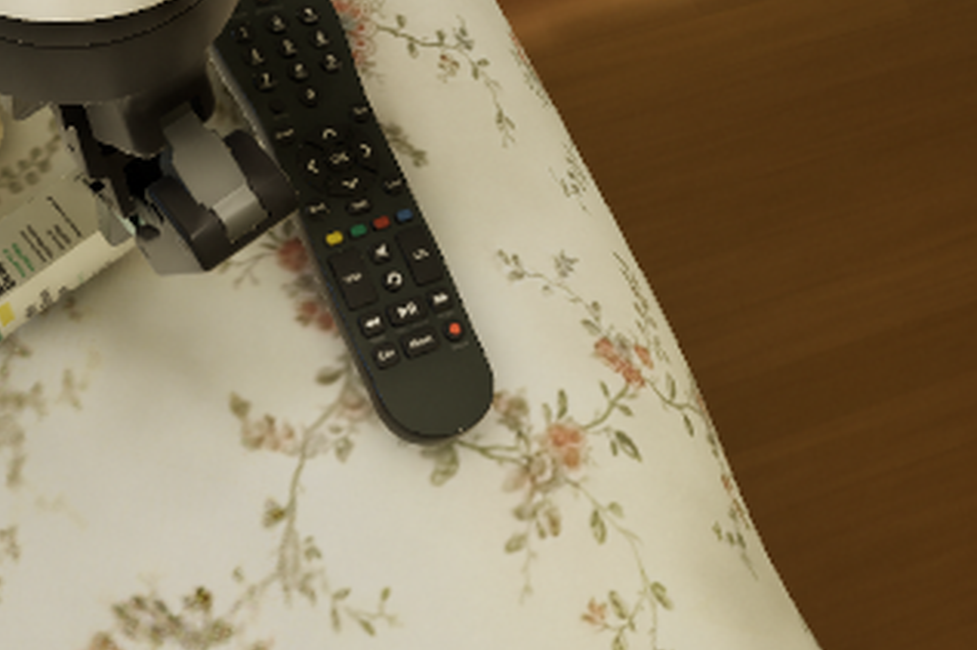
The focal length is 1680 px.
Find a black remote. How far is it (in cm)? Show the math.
Location: (423, 395)
Endpoints: (296, 227), (403, 177)
Span in the image = sqrt((403 - 296)**2 + (227 - 177)**2) = 118 px
Real span ~ 4.2 cm
Depth = focal length * real span / span in the image = 1680 * 4.2 / 118 = 59.8 cm
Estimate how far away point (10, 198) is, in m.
0.60
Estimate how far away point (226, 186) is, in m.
0.38
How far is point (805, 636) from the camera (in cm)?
62.0
